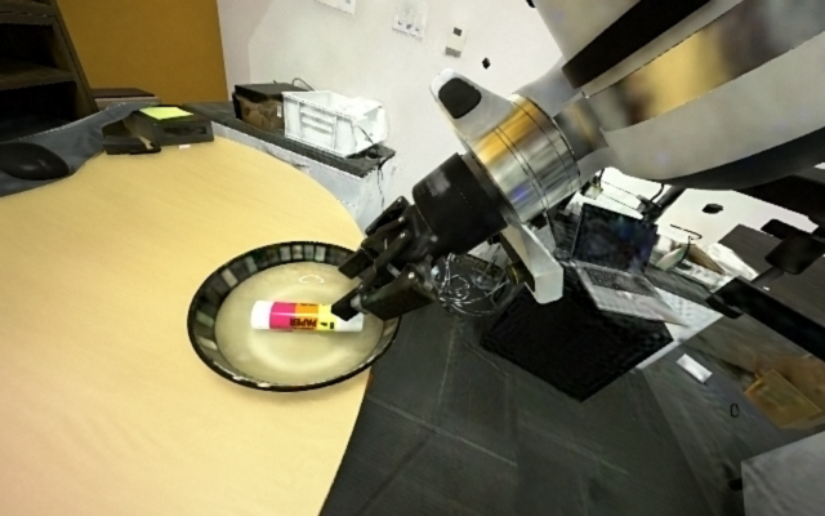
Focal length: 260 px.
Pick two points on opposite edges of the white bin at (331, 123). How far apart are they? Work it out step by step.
Real size ≈ 52.7 cm
Edges: (285, 123), (385, 123)
Apparent size = 385 - 285 = 100 px
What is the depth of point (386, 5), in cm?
123.4
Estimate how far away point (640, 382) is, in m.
1.424
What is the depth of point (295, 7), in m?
1.341
